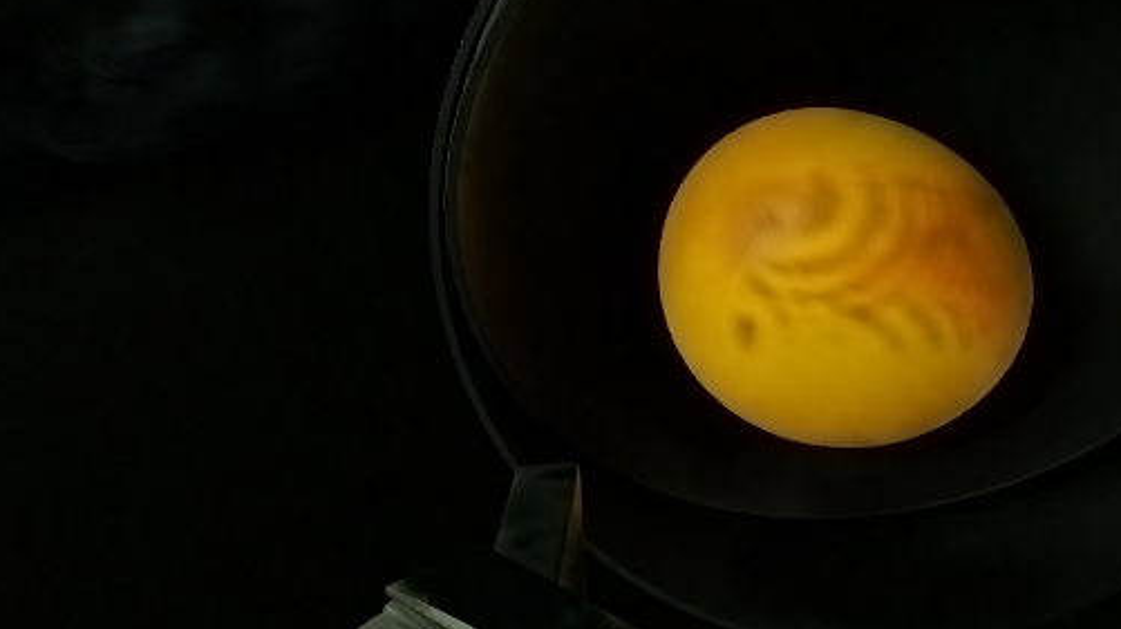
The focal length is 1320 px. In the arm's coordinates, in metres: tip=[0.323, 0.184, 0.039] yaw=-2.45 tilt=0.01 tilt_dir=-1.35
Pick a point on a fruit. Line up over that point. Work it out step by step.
Fruit: at (846, 276)
Going straight down, the gripper lands at: (851, 324)
Error right in the image ≈ -0.002 m
Error up in the image ≈ 0.009 m
Image right, in the arm's axes = (cos(yaw), sin(yaw)) = (cos(-2.45), sin(-2.45)) = (-0.770, -0.638)
Image up, in the arm's axes = (-sin(yaw), cos(yaw)) = (0.638, -0.770)
Move = error right · image right + error up · image up = -0.002 · (-0.770, -0.638) + 0.009 · (0.638, -0.770) = (0.007, -0.006) m
Goal = tip + move = (0.323, 0.184) + (0.007, -0.006) = (0.330, 0.178) m
Length of the move = √(0.007² + (-0.006)²) = 0.009 m
Lined up already (within 0.02 m)? 0.009 < 0.02, so yes
